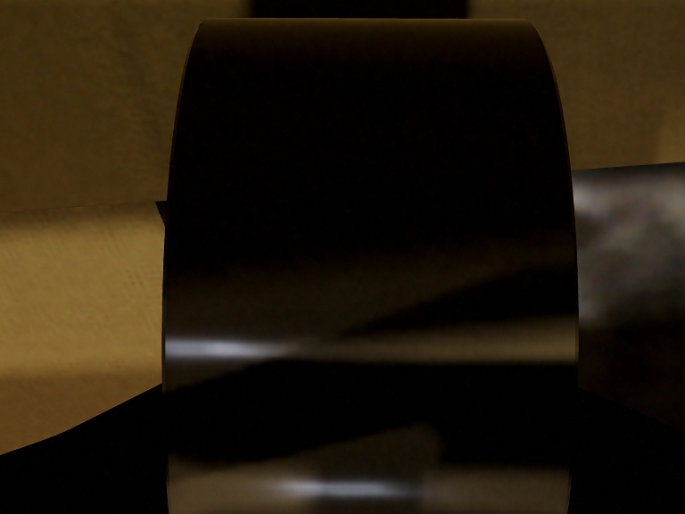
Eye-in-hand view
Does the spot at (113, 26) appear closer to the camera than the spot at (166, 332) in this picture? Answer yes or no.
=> No.
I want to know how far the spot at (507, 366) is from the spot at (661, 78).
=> 5.1in.
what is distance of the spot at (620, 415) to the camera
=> 4.3in.
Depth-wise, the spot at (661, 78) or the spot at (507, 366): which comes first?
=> The spot at (507, 366).
